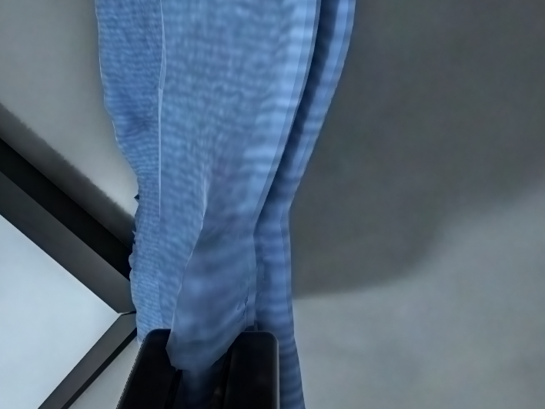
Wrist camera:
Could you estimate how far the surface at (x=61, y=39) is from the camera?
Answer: 20.9 centimetres.
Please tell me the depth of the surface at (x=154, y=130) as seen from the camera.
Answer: Estimated at 18.9 centimetres.
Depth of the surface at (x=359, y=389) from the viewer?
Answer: 23.2 centimetres or so.
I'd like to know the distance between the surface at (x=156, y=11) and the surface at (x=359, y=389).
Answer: Somewhere around 17.3 centimetres.
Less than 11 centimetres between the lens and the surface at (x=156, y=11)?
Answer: No.
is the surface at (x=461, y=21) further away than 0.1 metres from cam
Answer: Yes.
